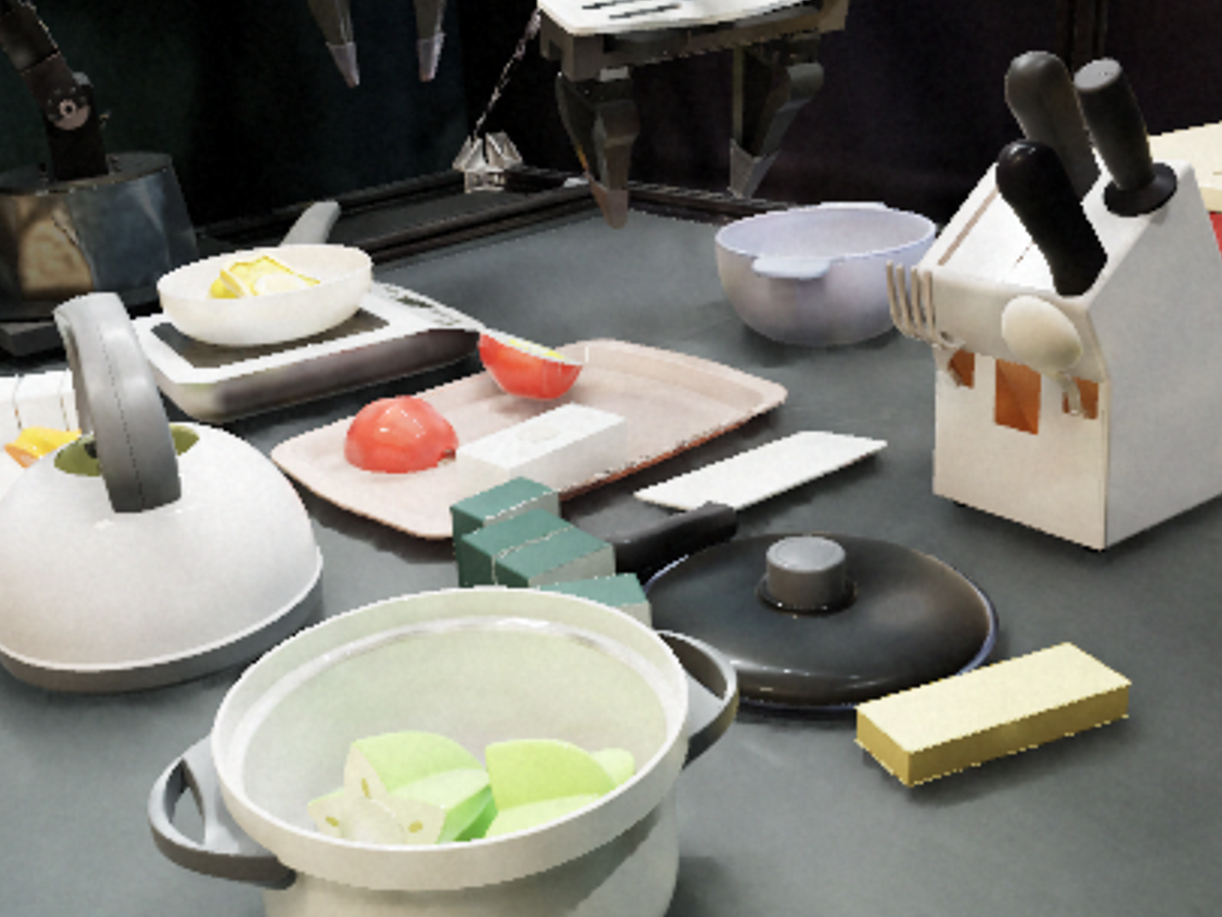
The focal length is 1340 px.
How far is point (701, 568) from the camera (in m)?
0.483
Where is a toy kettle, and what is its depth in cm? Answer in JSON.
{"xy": [140, 556], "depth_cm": 45.1}
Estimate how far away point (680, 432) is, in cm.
63.4
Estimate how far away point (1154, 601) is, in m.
0.458
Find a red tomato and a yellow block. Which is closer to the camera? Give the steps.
Red tomato: at (393, 420), depth ≈ 62.3 cm
Yellow block: at (951, 710), depth ≈ 38.7 cm
Compare the depths: 38.7 < 62.3
Closer: yellow block
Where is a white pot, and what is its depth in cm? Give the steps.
Position in the image: (257, 773)
Edges: (217, 716), (675, 876)
Size in the image = √((675 - 217)² + (876 - 716)²) = 485 px
Physical size ≈ 12.0 cm
Depth = focal length × physical size / size in the image = 1340 × 12.0 / 485 = 33.2 cm
